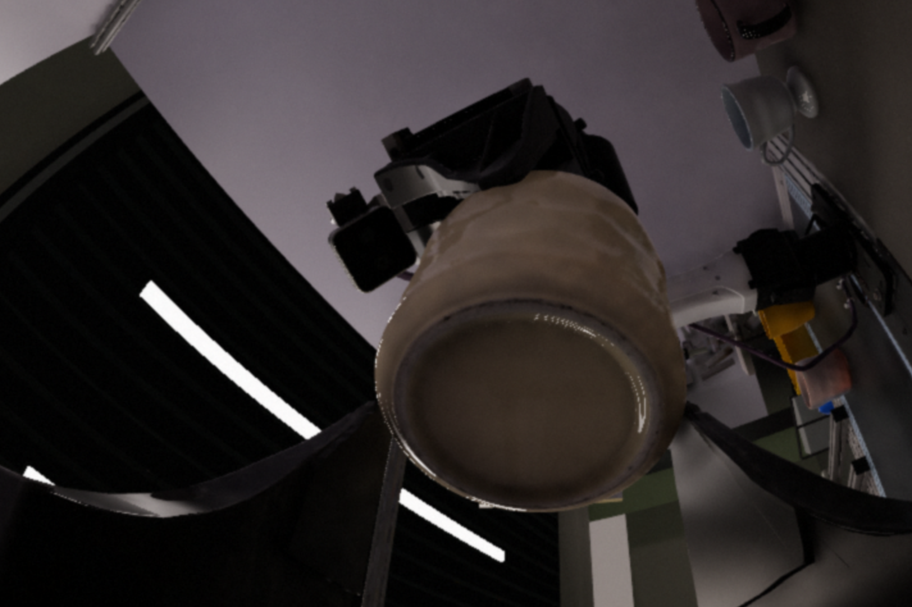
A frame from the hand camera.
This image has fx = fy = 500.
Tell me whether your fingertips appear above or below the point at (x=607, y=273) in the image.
below
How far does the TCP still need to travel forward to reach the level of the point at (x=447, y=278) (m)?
0.005 metres
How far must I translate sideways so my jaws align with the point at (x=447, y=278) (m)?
left by 0.019 metres
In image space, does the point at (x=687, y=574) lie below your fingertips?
yes
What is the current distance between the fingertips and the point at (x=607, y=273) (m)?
0.044 metres
